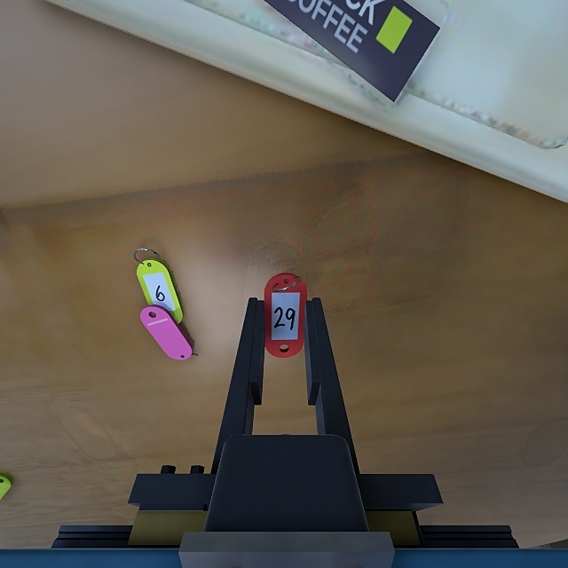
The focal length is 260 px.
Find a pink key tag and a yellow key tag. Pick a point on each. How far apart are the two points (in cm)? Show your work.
Pink key tag: at (163, 322), depth ~ 17.8 cm
Yellow key tag: at (157, 283), depth ~ 17.1 cm
Offset across the image ~ 2.7 cm
Depth offset = 17.8 - 17.1 = 0.7 cm
Total distance = sqrt(offset across the image**2 + depth offset**2) = sqrt(2.7**2 + 0.7**2) = 2.8 cm
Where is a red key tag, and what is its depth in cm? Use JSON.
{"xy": [276, 302], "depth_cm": 12.7}
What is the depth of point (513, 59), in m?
0.119
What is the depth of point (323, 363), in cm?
9.9
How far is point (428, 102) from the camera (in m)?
0.122
